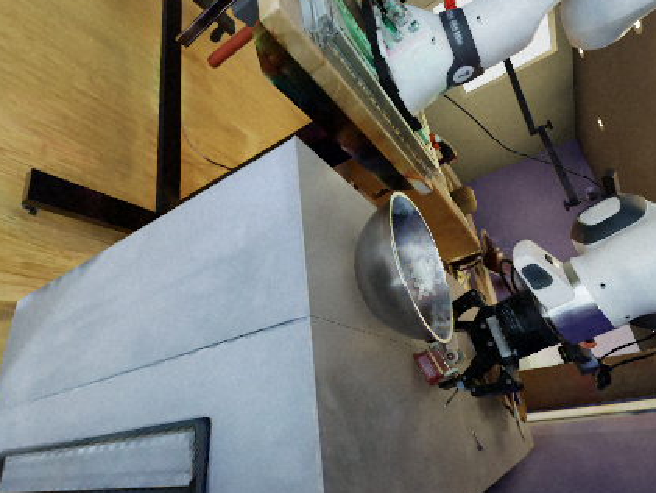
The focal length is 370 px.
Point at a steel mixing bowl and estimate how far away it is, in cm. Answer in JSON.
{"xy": [415, 289], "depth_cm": 54.1}
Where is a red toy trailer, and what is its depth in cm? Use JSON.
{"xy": [430, 362], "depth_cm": 51.9}
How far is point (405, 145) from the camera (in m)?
0.774
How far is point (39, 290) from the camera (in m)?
0.728
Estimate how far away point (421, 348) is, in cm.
57.7
